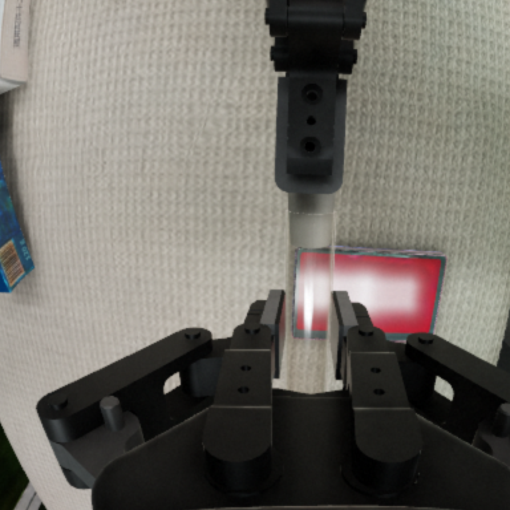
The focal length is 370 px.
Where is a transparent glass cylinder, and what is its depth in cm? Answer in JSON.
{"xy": [302, 230], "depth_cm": 13.8}
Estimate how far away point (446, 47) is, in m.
0.264
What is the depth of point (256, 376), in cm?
8.1
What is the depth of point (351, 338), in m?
0.112
